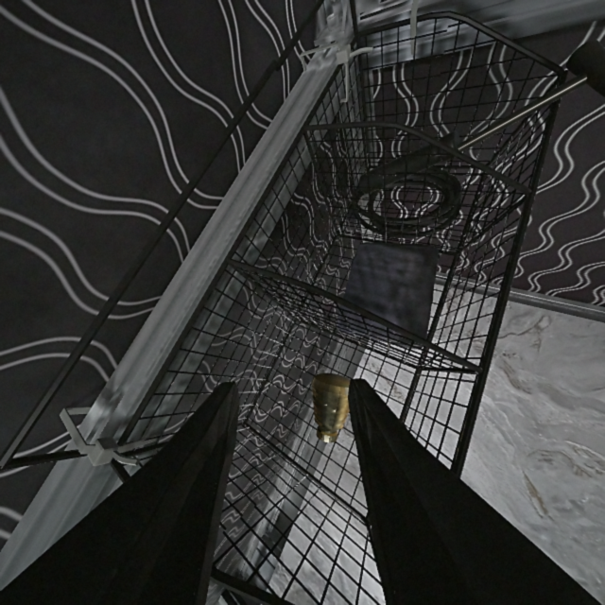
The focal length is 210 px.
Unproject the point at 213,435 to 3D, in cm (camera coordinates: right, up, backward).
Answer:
(-2.9, -4.3, -7.0)

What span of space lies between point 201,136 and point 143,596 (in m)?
0.20

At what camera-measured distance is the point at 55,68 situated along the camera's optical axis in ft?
0.27

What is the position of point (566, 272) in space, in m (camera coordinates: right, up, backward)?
(0.431, 0.049, -0.349)

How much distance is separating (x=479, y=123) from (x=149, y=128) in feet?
1.04

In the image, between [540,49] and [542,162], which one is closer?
[542,162]

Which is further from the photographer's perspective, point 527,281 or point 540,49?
point 527,281

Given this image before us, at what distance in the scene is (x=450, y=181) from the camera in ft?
0.70

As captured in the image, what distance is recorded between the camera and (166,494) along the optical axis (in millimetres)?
48

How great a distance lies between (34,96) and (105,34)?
0.04 metres

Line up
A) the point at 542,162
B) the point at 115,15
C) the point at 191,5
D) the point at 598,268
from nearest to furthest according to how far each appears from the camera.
the point at 115,15 < the point at 191,5 < the point at 542,162 < the point at 598,268

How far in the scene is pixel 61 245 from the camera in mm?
95

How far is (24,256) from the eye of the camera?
0.09 m

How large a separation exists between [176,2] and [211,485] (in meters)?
0.22

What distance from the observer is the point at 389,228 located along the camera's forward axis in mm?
219

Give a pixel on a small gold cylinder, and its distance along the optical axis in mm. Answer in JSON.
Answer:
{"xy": [330, 388], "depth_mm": 160}

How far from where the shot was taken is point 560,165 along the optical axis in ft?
0.78

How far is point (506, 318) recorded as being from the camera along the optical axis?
0.39 m

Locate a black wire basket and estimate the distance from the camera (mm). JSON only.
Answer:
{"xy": [474, 408], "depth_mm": 100}
